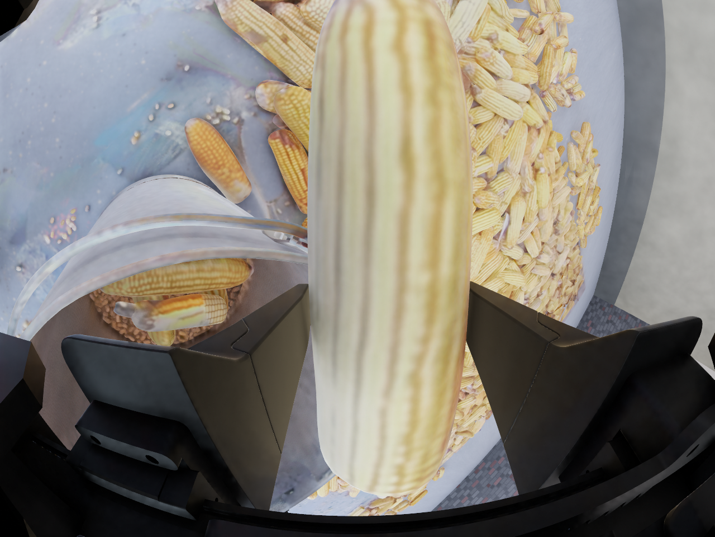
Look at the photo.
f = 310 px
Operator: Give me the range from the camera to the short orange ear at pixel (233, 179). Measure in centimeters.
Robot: 39.9cm
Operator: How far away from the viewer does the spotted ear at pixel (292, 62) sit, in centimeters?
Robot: 37.0cm
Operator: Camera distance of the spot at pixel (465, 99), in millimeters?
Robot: 79mm
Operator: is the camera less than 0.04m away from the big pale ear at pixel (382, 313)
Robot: no
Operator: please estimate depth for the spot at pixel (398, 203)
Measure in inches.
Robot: 2.9in
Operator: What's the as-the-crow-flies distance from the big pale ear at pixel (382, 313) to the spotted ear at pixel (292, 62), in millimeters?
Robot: 433mm
